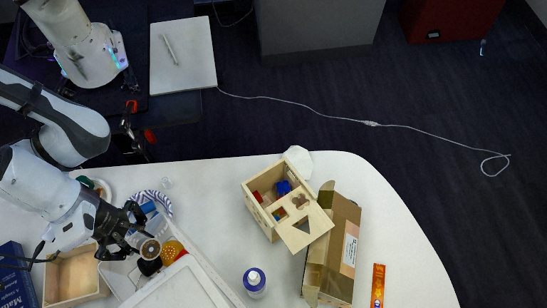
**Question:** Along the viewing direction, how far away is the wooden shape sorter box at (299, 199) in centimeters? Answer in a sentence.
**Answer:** It's roughly 98 cm from the lens.

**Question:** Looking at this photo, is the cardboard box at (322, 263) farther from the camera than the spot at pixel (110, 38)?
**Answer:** Nope.

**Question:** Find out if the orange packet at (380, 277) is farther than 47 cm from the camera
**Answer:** Yep.

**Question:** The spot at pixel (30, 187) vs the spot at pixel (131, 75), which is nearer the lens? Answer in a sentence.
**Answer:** The spot at pixel (30, 187) is closest.

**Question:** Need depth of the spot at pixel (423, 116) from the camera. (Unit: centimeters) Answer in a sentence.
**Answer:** That's 205 cm.

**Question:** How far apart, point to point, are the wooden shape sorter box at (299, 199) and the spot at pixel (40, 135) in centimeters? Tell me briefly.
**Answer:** Estimated: 63 cm.

